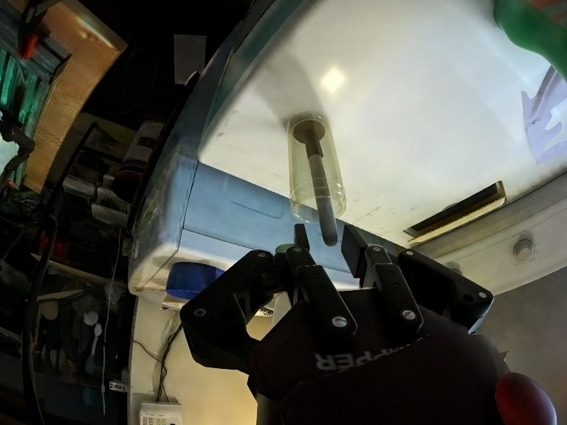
Fingertips to the paper towel sheet at (x=538, y=142): how far, in inches? Roughly is fine. Answer in a sentence.
Answer: Measured at the fingertips, my distance to the paper towel sheet at (x=538, y=142) is 15 inches.
Fingertips to the clear container at (x=316, y=168): how far, in inches? Roughly is fine. Answer in a sentence.
Answer: Measured at the fingertips, my distance to the clear container at (x=316, y=168) is 2 inches.
Fingertips to the point at (x=455, y=46): how far, in inches? Roughly is fine. Answer in a sentence.
Answer: Measured at the fingertips, my distance to the point at (x=455, y=46) is 8 inches.
Fingertips to the point at (x=323, y=7): how far, in inches? Roughly is fine. Answer in a sentence.
Answer: Measured at the fingertips, my distance to the point at (x=323, y=7) is 7 inches.
Fingertips to the point at (x=497, y=188): how far, in inches? Roughly is fine. Answer in a sentence.
Answer: Measured at the fingertips, my distance to the point at (x=497, y=188) is 16 inches.
